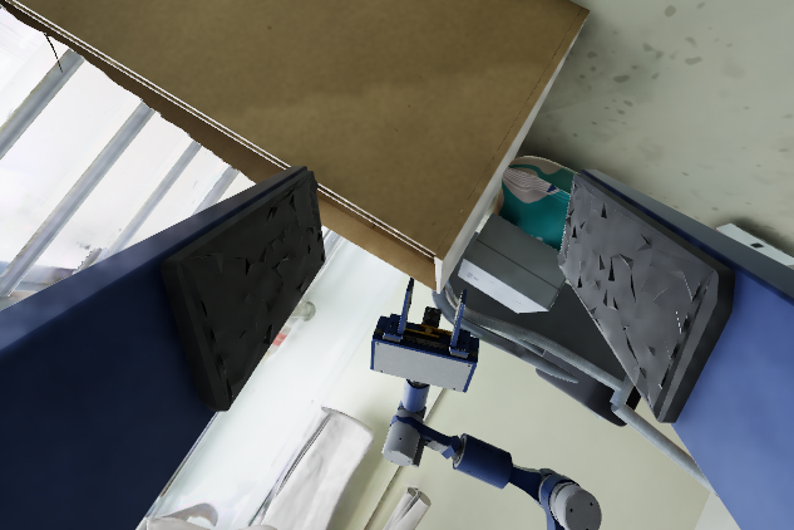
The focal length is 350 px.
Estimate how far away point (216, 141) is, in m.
0.264
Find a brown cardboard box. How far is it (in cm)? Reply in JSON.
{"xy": [300, 29], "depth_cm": 12.7}
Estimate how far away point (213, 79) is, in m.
0.125
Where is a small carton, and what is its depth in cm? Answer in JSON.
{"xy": [518, 276], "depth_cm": 20.7}
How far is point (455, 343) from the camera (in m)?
0.490
